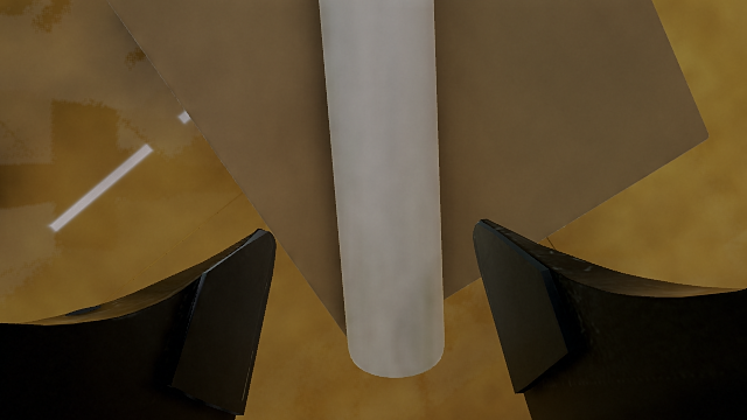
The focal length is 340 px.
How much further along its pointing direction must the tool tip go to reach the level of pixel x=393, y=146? approx. 0.046 m
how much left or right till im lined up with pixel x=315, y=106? left 0.033 m
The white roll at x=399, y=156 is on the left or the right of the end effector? right
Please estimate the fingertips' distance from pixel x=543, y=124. approx. 0.161 m
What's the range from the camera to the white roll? approx. 0.172 m
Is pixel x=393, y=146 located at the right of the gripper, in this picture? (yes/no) yes
